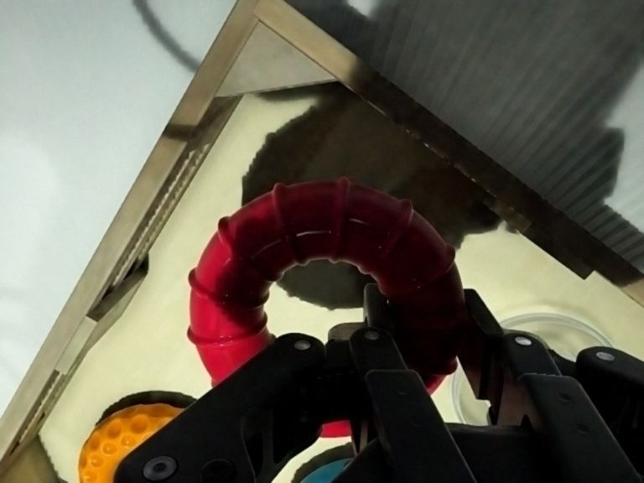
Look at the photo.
**Question:** Report the point-to-point distance between the red donut toy at (314,223) and the point at (76,200). Report lengths in m.
**Answer:** 0.145 m

**Question:** Report the point-to-point distance between the point at (277,204) and the point at (350,403). Report lengths in m.
**Answer:** 0.060 m

**Question:** Report the point-to-point distance between the point at (189,403) and the point at (330,173). Report lengths in m.
**Answer:** 0.149 m

**Question:** Report the point-to-point distance between the point at (111,2) and the point at (17,452). Report lengths in m.
**Answer:** 0.222 m

